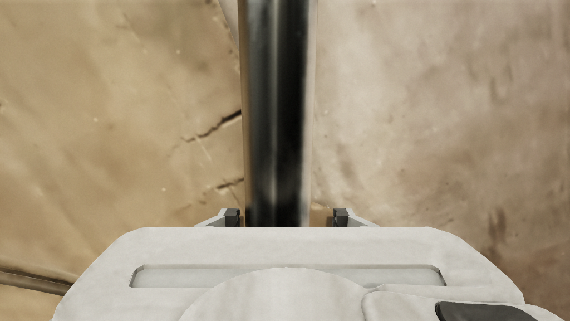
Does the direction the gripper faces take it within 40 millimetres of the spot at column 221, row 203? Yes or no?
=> No
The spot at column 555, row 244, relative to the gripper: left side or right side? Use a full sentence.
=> The spot at column 555, row 244 is positioned to the gripper's right.
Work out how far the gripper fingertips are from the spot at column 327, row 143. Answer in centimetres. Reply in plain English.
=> Straight-line range from the fingertips to the spot at column 327, row 143: 7.5 centimetres.
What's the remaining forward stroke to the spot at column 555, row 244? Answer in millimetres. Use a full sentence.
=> To be level with the spot at column 555, row 244, the gripper must still advance 40 millimetres.
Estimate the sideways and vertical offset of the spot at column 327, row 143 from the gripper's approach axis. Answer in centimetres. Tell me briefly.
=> The gripper should go 3.8 centimetres right and 5.6 centimetres up.
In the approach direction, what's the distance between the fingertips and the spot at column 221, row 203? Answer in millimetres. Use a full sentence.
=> Projected onto the approach axis, the distance from the fingertips to the spot at column 221, row 203 comes to 22 millimetres.
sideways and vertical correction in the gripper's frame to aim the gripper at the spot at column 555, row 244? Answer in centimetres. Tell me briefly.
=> It's 28.4 centimetres right and 5.3 centimetres down.
